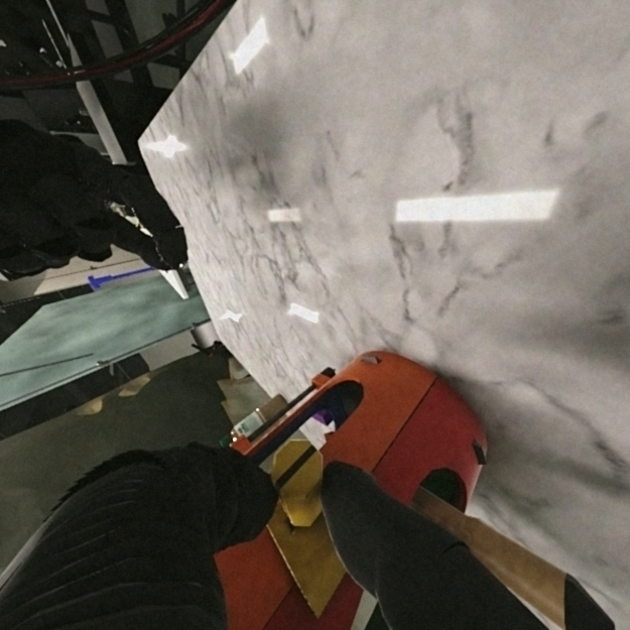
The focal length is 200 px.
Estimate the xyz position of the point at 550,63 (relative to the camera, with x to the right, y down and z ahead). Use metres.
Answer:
(0.089, -0.095, 0.076)

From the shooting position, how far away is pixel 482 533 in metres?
0.106

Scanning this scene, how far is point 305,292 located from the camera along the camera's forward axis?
0.864 feet

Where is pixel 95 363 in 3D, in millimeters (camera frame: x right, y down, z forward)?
(-1422, 316, 1349)

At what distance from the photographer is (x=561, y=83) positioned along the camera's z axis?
0.076 metres

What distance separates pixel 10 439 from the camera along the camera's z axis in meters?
0.695

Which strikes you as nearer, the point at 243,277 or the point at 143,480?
the point at 143,480

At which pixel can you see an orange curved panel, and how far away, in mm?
(389, 381), 163 mm

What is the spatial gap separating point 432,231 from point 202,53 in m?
0.312

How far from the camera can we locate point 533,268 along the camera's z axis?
102 millimetres

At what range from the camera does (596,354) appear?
0.320 ft

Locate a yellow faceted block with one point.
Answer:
[298,487]

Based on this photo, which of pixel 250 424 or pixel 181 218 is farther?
pixel 181 218

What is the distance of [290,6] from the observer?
13.7 cm

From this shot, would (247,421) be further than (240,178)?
Yes

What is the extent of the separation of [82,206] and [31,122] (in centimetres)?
85.4

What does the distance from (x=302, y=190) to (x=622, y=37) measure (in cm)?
17.3

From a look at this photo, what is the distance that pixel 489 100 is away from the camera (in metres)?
0.091

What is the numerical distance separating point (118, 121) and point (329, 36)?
2.699ft
